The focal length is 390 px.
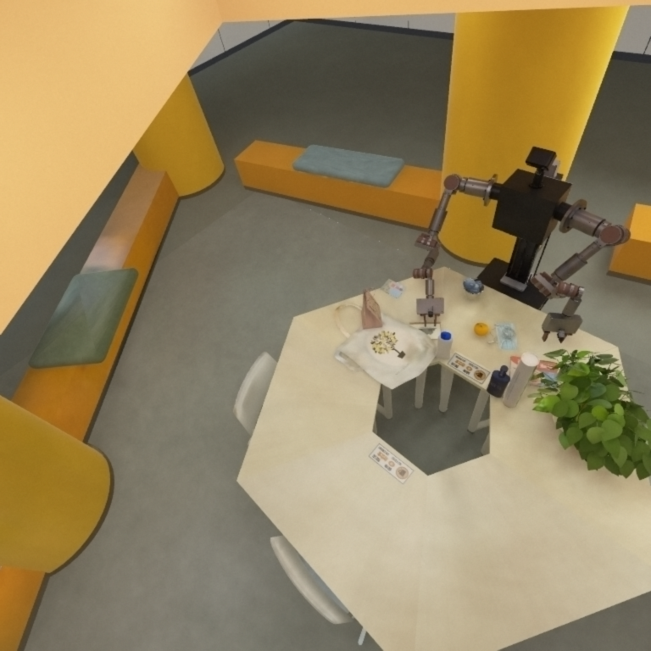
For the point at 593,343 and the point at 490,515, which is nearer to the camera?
the point at 490,515

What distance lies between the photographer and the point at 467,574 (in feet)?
4.962

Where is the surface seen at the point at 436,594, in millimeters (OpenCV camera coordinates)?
(423, 1022, 1489)

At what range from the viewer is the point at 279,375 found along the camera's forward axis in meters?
2.185

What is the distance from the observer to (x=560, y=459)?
1703mm

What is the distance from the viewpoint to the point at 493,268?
9.488 feet

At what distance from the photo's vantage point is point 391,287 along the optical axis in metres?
2.439

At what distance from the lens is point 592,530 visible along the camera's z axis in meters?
1.534

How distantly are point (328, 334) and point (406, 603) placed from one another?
1.326 m

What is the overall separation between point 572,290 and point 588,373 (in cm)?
39.8

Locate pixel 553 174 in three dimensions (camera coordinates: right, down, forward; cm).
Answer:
(120.5, -80.1, 207.6)

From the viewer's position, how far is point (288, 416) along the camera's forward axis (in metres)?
2.028

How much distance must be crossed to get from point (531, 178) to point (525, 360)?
1.055 meters

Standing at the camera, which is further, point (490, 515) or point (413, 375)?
point (413, 375)

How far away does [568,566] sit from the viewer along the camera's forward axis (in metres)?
1.478

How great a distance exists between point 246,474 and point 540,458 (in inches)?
52.74

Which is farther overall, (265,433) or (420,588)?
(265,433)
